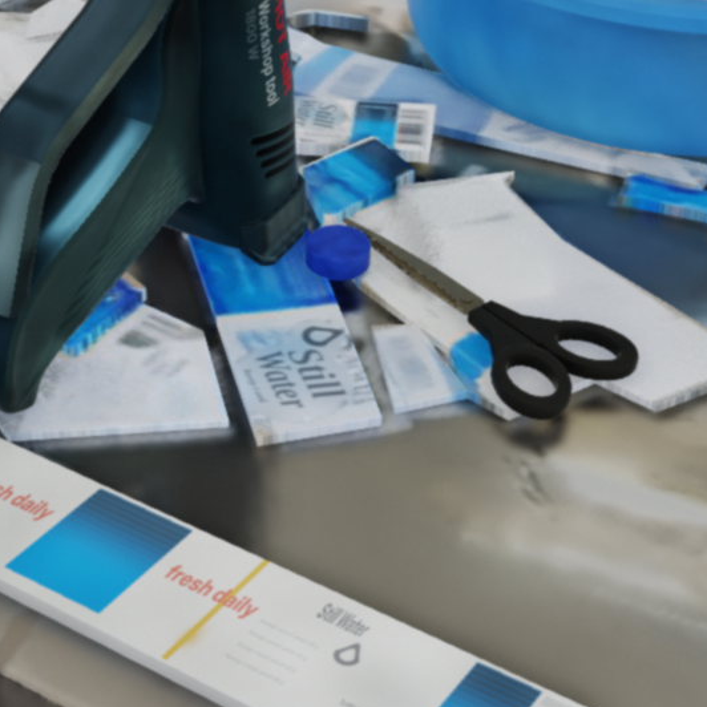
real distance the dark teal heat gun at (37, 238) to the blue basin at (665, 61) - 324 mm
the loose blue cap at (332, 249) depth - 741 mm
proximity winner the spot at pixel (116, 493) vs the blue basin at (665, 61) - The spot at pixel (116, 493)
the spot at pixel (580, 116) distance from viewpoint - 829 mm
the spot at pixel (75, 558) distance from the black handled scissors at (542, 338) - 223 mm
the dark teal heat gun at (37, 238) depth estimate - 638 mm
camera-to-black handled scissors at (542, 338) distance - 702 mm
